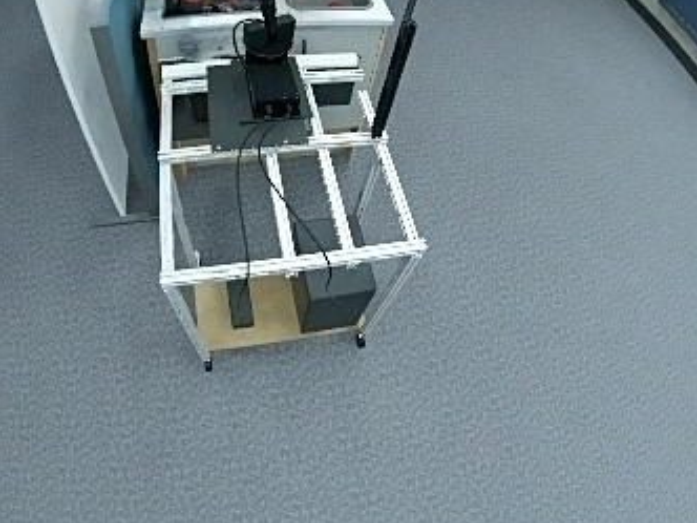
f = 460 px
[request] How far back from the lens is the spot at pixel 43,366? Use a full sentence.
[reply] Looking through the camera, the spot at pixel 43,366 is about 1.12 m away.
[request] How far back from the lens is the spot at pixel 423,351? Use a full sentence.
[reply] Looking through the camera, the spot at pixel 423,351 is about 1.36 m away.
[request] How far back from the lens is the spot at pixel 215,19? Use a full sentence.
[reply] Looking through the camera, the spot at pixel 215,19 is about 0.97 m away.
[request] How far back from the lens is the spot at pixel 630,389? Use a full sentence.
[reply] Looking through the camera, the spot at pixel 630,389 is about 1.40 m away.
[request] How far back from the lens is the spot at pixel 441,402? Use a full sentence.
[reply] Looking through the camera, the spot at pixel 441,402 is about 1.30 m away.
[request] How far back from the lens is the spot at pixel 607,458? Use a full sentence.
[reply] Looking through the camera, the spot at pixel 607,458 is about 1.28 m away.
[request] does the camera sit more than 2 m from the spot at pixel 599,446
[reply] no
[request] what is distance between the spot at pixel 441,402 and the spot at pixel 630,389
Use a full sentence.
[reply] The real-world distance between the spot at pixel 441,402 and the spot at pixel 630,389 is approximately 0.75 m.
